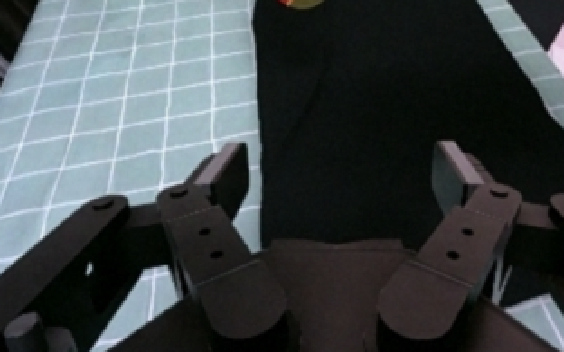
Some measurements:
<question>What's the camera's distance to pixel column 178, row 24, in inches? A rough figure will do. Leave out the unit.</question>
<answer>18</answer>
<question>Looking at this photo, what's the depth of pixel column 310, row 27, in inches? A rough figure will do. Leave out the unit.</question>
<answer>16</answer>
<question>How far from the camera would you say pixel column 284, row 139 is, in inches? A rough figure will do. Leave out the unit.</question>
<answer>14</answer>
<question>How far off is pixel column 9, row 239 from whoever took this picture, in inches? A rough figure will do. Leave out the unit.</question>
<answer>14</answer>
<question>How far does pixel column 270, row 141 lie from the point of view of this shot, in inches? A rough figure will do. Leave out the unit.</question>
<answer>14</answer>
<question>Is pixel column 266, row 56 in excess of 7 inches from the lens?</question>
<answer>yes</answer>
